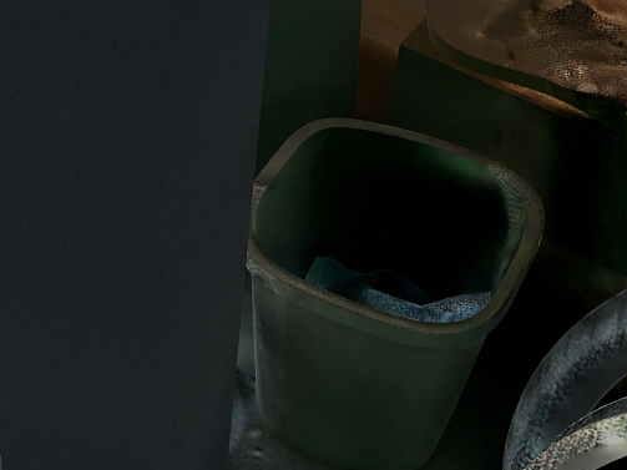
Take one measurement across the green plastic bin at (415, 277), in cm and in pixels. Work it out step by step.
True size ≈ 34.3 cm
Edges: (282, 442), (435, 138)
Apparent size = √((435 − 282)² + (442 − 138)²) = 340 px
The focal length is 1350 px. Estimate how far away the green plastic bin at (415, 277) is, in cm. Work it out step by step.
Distance from the camera = focal length × true size / apparent size = 1350 × 34.3 / 340 = 136.2 cm
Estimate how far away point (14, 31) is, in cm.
78.1
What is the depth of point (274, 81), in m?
1.442
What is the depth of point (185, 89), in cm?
80.0
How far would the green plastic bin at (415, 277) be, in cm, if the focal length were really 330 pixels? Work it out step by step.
Distance from the camera = focal length × true size / apparent size = 330 × 34.3 / 340 = 33.3 cm
